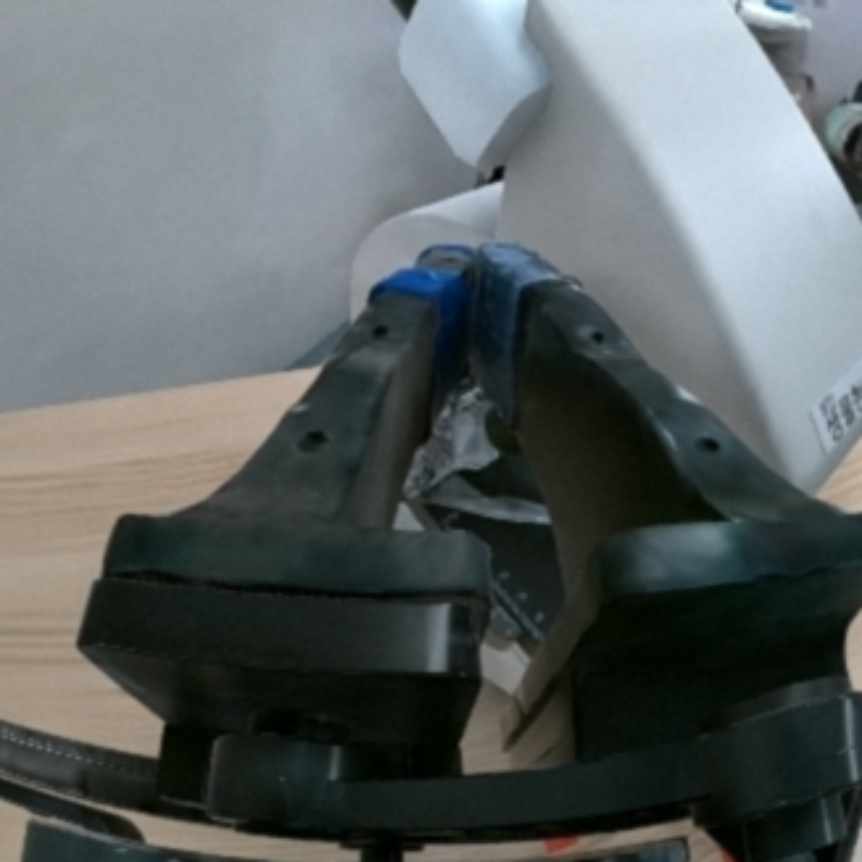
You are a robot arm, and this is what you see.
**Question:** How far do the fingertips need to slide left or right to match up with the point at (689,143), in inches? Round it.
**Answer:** Seen from the wrist camera, the point at (689,143) is offset from the fingertips by 2 in to the right.

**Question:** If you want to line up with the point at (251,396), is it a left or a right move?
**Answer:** To line up with the point at (251,396), the gripper must shift left.

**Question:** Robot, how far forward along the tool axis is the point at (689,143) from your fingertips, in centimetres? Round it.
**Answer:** Measured along the approach axis, the fingertips are short of the point at (689,143) by 2 cm.

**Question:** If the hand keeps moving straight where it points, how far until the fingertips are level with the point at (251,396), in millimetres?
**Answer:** Along where the gripper points, the separation between its tips and the point at (251,396) is 238 mm.

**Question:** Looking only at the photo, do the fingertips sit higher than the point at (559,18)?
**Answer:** No.

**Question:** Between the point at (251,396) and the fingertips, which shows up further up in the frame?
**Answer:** The fingertips are further up in the frame.

